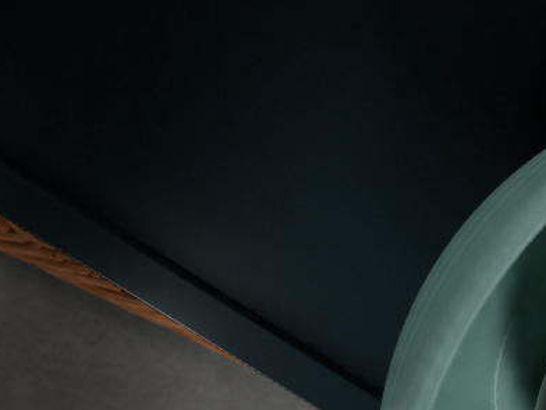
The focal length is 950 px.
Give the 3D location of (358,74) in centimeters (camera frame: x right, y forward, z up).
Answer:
(2.2, 23.8, 3.3)

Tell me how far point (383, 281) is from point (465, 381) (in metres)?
0.088

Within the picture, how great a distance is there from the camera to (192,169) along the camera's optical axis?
0.238 meters

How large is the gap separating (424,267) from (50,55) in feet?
0.349

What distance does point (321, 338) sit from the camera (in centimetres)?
25.0

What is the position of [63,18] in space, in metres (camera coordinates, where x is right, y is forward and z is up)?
(-0.048, 0.228, 0.043)

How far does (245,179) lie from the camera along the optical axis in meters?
0.240

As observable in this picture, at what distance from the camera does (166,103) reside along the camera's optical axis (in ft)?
0.768

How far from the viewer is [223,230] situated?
9.51 inches

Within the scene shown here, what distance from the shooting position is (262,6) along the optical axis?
0.233m

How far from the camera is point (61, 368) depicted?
0.315 metres

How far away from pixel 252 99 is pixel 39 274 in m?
0.109

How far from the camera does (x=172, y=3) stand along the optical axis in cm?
23.0

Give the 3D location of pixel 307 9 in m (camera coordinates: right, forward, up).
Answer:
(0.008, 0.234, 0.048)

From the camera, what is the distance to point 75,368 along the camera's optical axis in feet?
1.034
